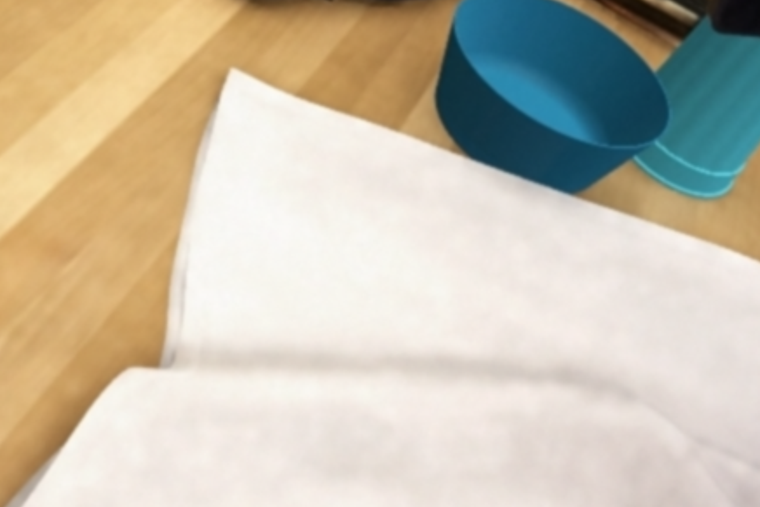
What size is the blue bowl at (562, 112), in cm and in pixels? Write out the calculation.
Real size ≈ 11.6 cm
Opposite edges: (444, 55), (663, 132)
Apparent size = √((663 − 444)² + (132 − 55)²) = 232 px
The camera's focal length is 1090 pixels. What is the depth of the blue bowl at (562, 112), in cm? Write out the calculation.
Depth = focal length × real size / apparent size = 1090 × 11.6 / 232 = 54.5 cm
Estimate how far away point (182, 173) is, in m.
0.475
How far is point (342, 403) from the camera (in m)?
0.389
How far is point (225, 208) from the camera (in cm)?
46.7
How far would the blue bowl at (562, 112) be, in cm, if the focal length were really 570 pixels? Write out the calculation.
Depth = focal length × real size / apparent size = 570 × 11.6 / 232 = 28.5 cm
